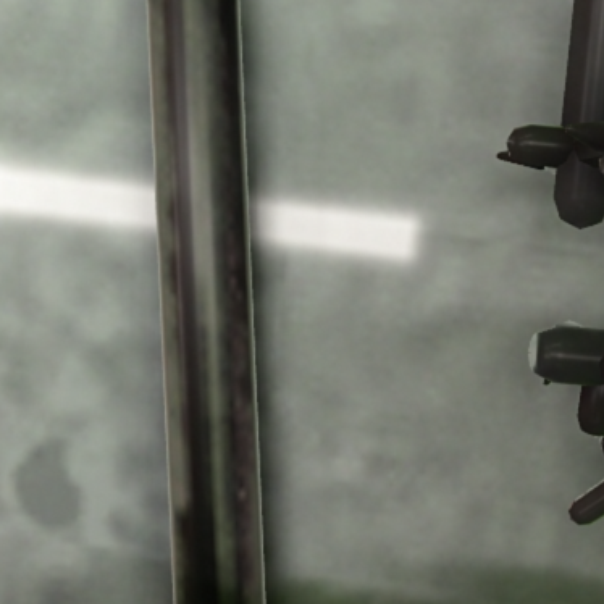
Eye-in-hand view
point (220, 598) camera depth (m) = 0.13
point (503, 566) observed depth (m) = 0.14
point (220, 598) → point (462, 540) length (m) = 0.04
